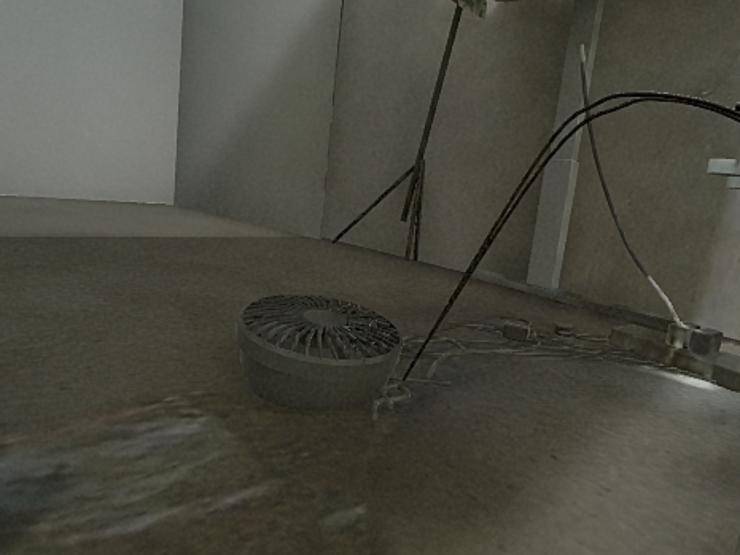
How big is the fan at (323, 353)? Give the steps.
True size ~ 18.3 cm
Edges: (240, 347), (399, 359)
Size in pixels = sqrt((399 - 240)**2 + (359 - 347)**2) = 159 px
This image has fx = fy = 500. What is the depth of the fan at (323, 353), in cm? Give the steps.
Distance from the camera = focal length * true size / size in pixels = 500 * 18.3 / 159 = 57.5 cm
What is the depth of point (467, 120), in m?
1.598
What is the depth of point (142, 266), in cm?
116.3
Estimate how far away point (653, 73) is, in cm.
125.1
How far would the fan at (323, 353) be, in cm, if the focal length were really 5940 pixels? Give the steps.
Distance from the camera = focal length * true size / size in pixels = 5940 * 18.3 / 159 = 683.7 cm
